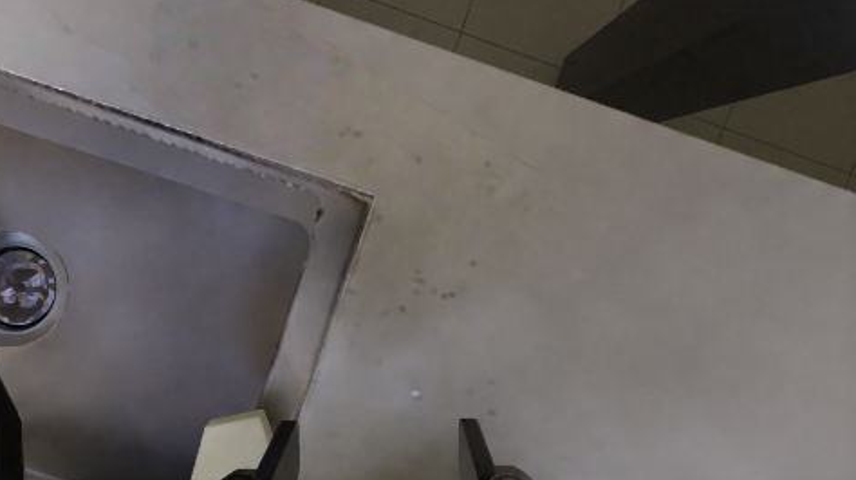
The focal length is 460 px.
Q: Does reaching pixel [230, 204] mean moving the hand left or right?
A: Left.
Q: How far does the hand need to go straight ahead to be even with the sink drain strainer at pixel [31, 300] in inches?
A: 10.6 inches.
Q: How far is pixel [176, 206] in front of your fingers, counting only the gripper's forward direction in inches?
A: 10.2 inches.
